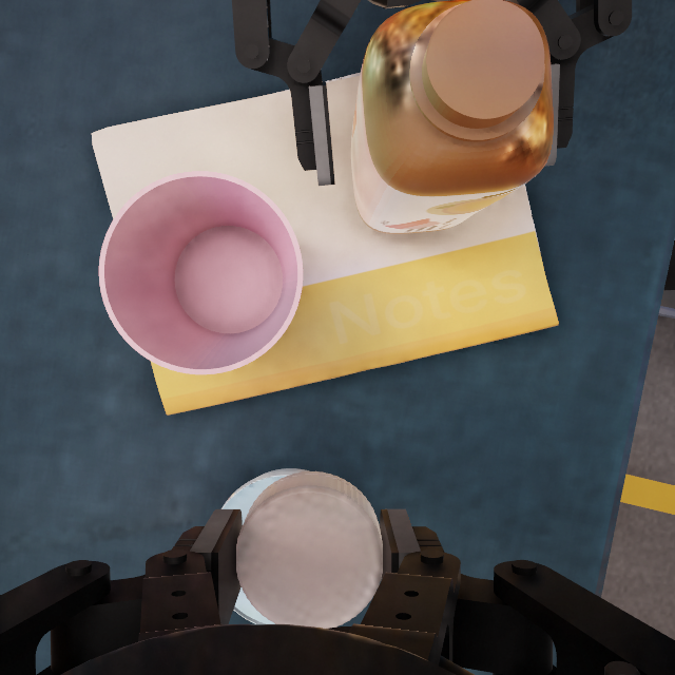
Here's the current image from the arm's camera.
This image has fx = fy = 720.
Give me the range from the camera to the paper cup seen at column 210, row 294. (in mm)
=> approx. 356 millimeters
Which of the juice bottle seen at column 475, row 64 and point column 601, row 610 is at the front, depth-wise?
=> point column 601, row 610
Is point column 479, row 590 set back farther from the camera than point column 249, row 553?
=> no
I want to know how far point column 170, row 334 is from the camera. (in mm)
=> approx. 310 millimeters
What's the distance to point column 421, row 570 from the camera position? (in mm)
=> approx. 146 millimeters
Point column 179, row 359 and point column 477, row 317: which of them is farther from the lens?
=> point column 477, row 317
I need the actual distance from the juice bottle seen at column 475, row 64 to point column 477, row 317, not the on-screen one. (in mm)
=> approx. 190 millimeters
